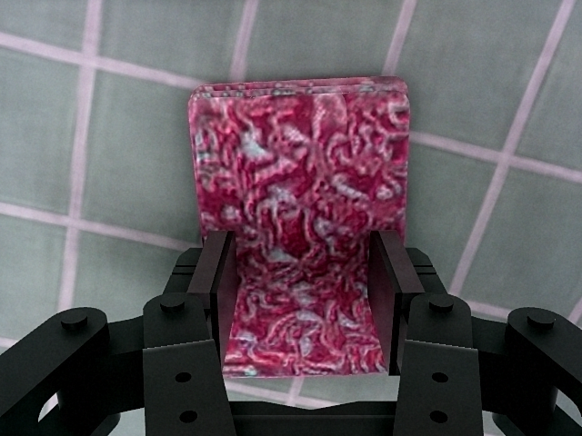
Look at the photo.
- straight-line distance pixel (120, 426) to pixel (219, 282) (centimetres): 9.8
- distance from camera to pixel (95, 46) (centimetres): 15.0
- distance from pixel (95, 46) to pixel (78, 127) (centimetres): 2.2
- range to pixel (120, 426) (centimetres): 19.9
